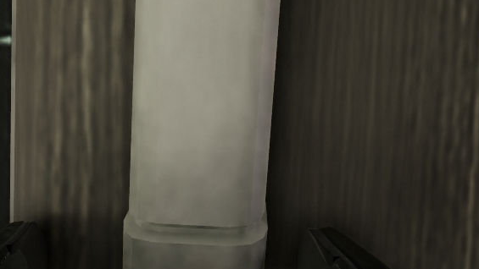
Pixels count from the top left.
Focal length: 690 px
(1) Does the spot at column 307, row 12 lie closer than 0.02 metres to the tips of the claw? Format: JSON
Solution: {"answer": false}
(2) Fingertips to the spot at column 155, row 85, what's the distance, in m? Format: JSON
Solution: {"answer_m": 0.030}
